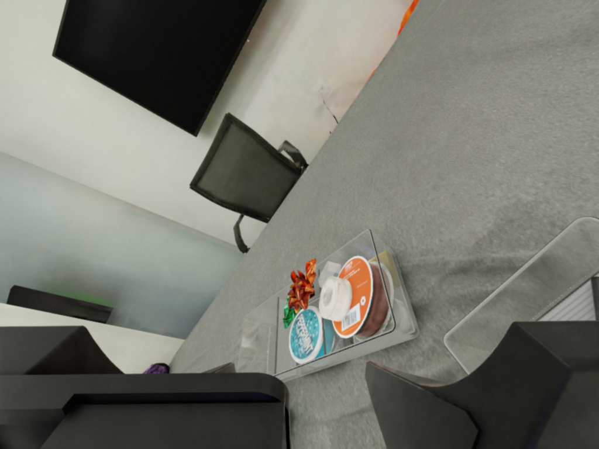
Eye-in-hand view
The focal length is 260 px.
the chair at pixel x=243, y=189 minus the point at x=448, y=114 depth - 41.3 in
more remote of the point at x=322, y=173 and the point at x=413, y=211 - the point at x=322, y=173
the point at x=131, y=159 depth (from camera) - 67.7 in
